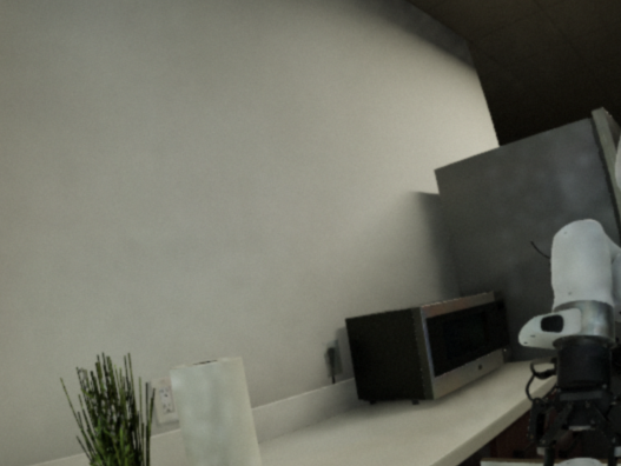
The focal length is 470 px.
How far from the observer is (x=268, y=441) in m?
1.188

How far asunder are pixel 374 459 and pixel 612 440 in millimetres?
562

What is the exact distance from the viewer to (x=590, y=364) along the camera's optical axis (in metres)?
0.480

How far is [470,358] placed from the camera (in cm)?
144.6

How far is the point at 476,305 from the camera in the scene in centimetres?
154.0

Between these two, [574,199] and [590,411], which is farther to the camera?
[574,199]

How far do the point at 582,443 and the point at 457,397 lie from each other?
0.701m

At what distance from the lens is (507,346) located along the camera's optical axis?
1.650 metres

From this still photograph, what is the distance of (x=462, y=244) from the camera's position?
6.321 ft

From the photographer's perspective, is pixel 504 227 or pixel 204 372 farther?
pixel 504 227

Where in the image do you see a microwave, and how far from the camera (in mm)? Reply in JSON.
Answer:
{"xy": [463, 352], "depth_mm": 1422}

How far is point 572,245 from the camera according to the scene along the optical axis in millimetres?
559

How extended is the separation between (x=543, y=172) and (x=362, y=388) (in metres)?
1.076

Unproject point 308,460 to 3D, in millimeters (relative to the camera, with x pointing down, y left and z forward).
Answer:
(505, 5, 955)

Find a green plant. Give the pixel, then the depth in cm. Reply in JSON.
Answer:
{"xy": [114, 465], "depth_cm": 53.1}

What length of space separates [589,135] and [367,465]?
1427 millimetres

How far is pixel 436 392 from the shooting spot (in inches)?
50.05

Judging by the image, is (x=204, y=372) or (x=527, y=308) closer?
(x=204, y=372)

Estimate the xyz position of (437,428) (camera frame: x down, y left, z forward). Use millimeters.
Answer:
(463, -309, 1023)
